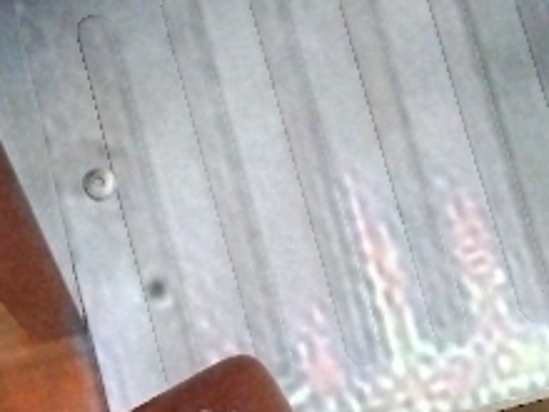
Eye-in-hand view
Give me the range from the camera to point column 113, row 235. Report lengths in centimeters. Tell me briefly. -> From where the picture was taken, point column 113, row 235 is about 29.6 centimeters away.
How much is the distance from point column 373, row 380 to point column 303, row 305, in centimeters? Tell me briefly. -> Straight-line distance, point column 373, row 380 to point column 303, row 305: 2.1 centimeters.
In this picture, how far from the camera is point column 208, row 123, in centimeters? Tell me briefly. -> Point column 208, row 123 has a depth from the camera of 30.2 centimeters.
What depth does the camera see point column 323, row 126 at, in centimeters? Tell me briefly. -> From the lens, point column 323, row 126 is about 30.3 centimeters away.
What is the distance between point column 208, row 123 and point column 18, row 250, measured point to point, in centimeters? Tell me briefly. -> The distance separating point column 208, row 123 and point column 18, row 250 is roughly 10.2 centimeters.
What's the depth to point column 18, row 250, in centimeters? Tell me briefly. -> The distance between the lens and point column 18, row 250 is 20.4 centimeters.
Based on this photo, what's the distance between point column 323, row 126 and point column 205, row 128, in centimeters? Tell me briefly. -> Point column 323, row 126 and point column 205, row 128 sit about 2.5 centimeters from each other.
